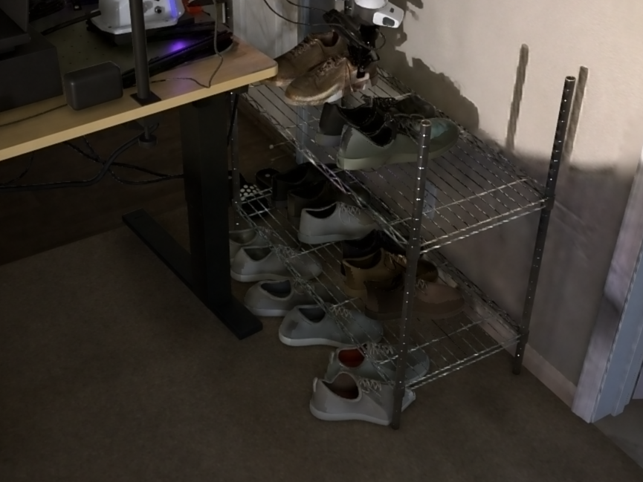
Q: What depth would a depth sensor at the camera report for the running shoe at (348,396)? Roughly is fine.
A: 2.4 meters.
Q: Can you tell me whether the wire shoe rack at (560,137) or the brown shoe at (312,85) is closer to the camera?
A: The wire shoe rack.
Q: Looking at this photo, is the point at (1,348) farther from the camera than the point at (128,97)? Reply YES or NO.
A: YES.
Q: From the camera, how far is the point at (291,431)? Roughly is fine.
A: 2.3 meters.
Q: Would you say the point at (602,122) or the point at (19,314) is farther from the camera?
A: The point at (19,314).
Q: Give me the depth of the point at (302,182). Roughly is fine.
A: 2.8 meters.
